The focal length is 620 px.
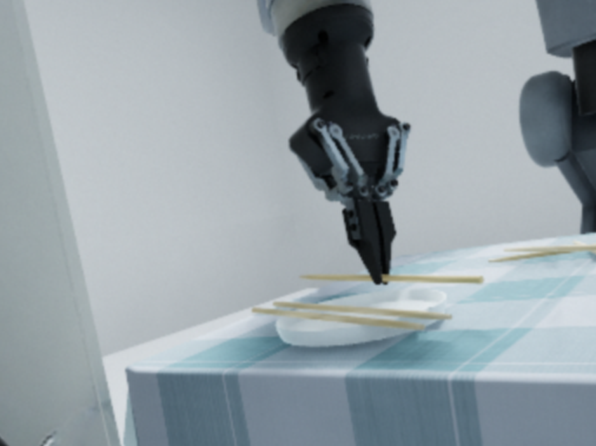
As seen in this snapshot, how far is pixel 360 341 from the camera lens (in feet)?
1.28

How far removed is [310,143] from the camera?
447mm

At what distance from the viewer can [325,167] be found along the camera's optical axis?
457mm

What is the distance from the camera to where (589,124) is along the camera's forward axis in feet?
3.19

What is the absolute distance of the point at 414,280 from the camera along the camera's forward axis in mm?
418

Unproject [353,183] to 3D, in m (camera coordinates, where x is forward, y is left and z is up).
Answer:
(0.452, -0.038, 0.027)

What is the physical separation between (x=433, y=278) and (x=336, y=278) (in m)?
0.11

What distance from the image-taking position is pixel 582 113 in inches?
36.98

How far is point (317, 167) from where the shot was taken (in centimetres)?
46.0

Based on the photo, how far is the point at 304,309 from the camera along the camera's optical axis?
0.49 meters

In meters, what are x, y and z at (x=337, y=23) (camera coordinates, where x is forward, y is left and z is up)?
(0.464, -0.027, 0.140)
